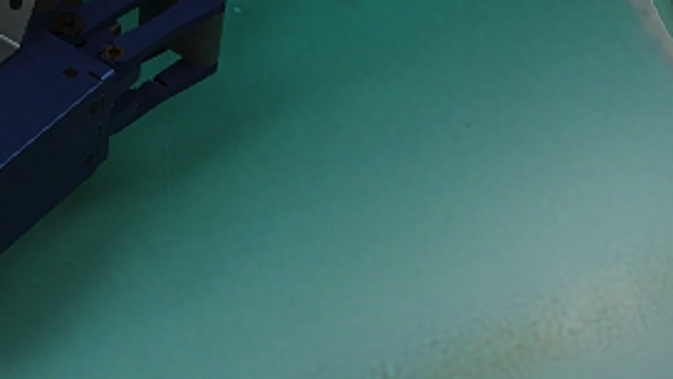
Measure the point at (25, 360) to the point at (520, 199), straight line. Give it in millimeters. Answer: Looks like 195 mm.
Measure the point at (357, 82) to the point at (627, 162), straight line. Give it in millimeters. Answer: Looks like 106 mm.
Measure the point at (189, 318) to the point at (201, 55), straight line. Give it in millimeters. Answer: Looks like 95 mm.
